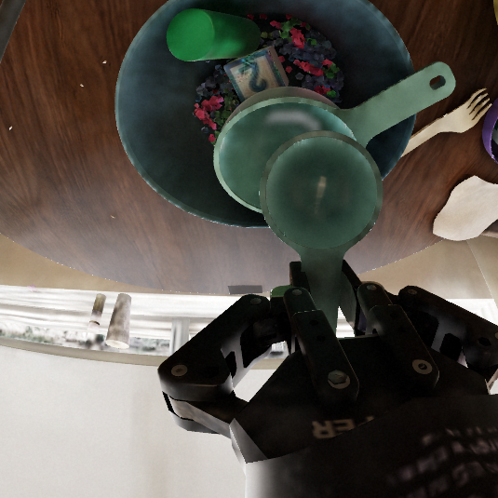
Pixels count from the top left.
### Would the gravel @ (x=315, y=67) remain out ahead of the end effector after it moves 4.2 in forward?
No.

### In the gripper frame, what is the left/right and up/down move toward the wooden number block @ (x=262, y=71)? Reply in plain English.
Go 1.2 in to the left and 4.8 in up.

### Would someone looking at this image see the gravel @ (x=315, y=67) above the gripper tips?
Yes.

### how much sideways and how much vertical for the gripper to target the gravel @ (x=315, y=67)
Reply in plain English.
That's 0.2 in to the right and 5.3 in up.

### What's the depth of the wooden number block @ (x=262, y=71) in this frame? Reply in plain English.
Estimated at 5.4 in.

